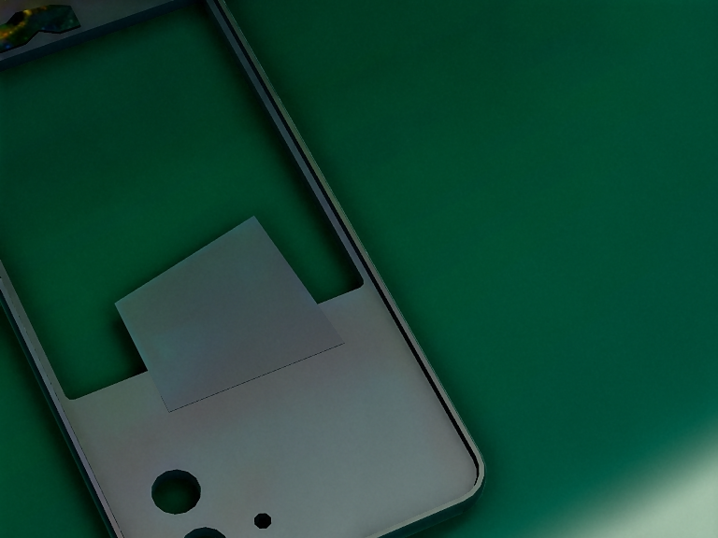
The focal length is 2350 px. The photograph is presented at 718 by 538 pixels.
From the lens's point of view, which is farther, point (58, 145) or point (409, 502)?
point (58, 145)

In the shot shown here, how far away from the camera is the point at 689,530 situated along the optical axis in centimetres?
47.5

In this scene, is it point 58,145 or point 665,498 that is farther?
point 58,145

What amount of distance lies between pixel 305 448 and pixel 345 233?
0.05m

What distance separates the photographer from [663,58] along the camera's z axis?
0.54 metres

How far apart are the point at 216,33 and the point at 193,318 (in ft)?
0.26

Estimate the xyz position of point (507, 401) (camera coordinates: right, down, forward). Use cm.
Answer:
(3.1, 2.7, 48.8)

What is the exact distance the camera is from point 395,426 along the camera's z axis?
478 millimetres

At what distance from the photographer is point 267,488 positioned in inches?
18.49

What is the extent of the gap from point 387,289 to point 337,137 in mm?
44

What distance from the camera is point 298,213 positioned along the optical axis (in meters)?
0.51

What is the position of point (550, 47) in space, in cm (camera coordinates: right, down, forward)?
(4.4, -5.1, 53.7)

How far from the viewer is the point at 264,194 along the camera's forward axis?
1.681ft

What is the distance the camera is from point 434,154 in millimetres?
520

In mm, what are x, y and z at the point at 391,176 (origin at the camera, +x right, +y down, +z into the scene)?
(7, -20, 516)

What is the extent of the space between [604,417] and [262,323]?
7.4cm

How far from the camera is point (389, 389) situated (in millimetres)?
483

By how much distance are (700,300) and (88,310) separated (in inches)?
5.14

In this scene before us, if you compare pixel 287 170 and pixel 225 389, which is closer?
pixel 225 389

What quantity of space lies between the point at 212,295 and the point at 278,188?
0.112 feet

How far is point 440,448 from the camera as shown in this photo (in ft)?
1.56
